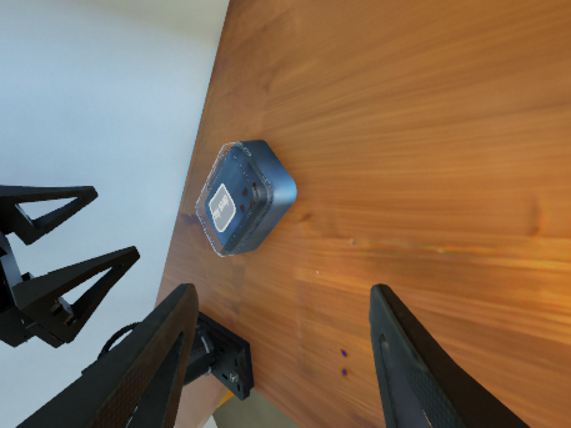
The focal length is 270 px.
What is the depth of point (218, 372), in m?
0.399
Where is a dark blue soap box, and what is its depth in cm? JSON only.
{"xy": [229, 195], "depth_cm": 27.8}
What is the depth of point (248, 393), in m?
0.357
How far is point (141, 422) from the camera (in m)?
0.076
